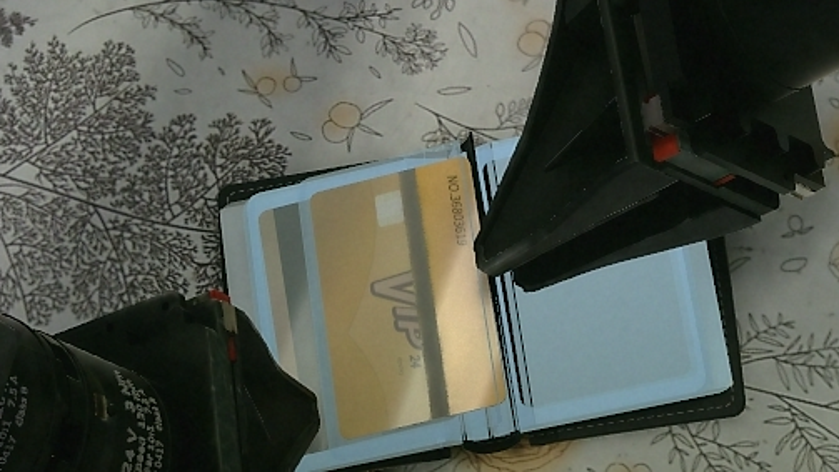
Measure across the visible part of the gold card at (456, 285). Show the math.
Actual span: about 1.5 cm
Edges: (432, 289), (478, 282)
Span in pixels = sqrt((478 - 432)^2 + (289 - 282)^2) = 47 px
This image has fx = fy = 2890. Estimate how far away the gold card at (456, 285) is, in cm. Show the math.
Distance = focal length * actual span / span in pixels = 2890 * 1.5 / 47 = 92.2 cm
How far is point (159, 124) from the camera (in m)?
0.967
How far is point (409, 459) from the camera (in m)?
0.898
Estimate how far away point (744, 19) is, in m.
0.837
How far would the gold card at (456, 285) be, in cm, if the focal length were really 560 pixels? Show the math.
Distance = focal length * actual span / span in pixels = 560 * 1.5 / 47 = 17.9 cm
